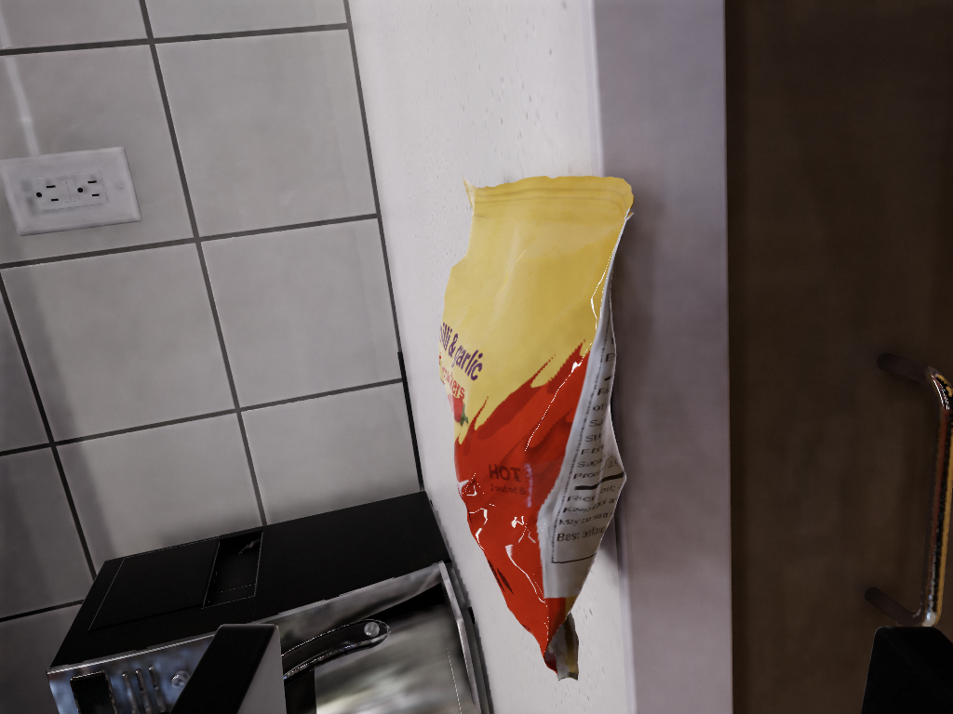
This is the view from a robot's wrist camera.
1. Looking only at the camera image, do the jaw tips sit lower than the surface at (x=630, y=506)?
Yes.
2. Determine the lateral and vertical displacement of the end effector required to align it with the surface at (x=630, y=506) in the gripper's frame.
Right: 3 centimetres, down: 3 centimetres.
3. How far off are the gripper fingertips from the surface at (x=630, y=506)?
11 centimetres.
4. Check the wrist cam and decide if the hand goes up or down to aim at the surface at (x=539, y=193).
Up.
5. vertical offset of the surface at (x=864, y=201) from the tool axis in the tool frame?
Up: 6 centimetres.
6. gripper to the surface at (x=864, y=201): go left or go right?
Right.
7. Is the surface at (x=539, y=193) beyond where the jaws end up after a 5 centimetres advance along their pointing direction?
Yes.
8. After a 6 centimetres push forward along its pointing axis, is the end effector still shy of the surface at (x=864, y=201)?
Yes.
